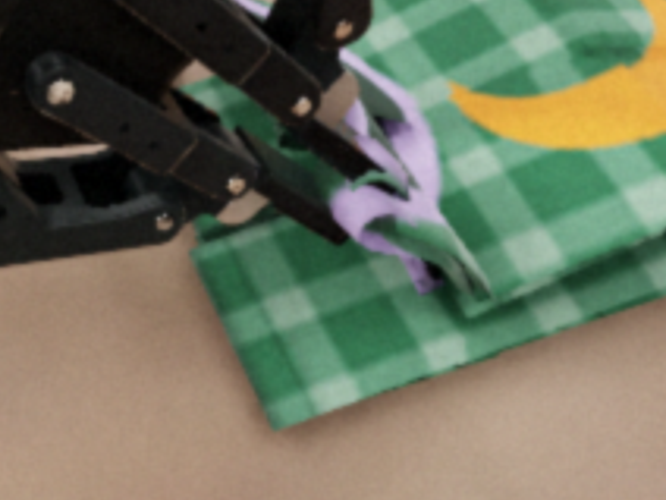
[request] How much greater is the camera distance to point (262, 306) than to point (428, 246) (inches)? Round it. Return JSON.
[reply] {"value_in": 2}
[request] camera to point (218, 259) distance pls
I need it in inches. Round it. Return JSON.
[reply] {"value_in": 14}
[request] So how much further back is point (626, 149) than point (328, 77), then (inches)? Round it. Return JSON.
[reply] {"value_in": 4}
[request] Please tell me the depth of point (551, 89) as seen from the camera. I need it in inches. Round it. Return JSON.
[reply] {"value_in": 15}
[request] What's the depth to point (133, 479) (inches)? Round it. Return JSON.
[reply] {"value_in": 12}
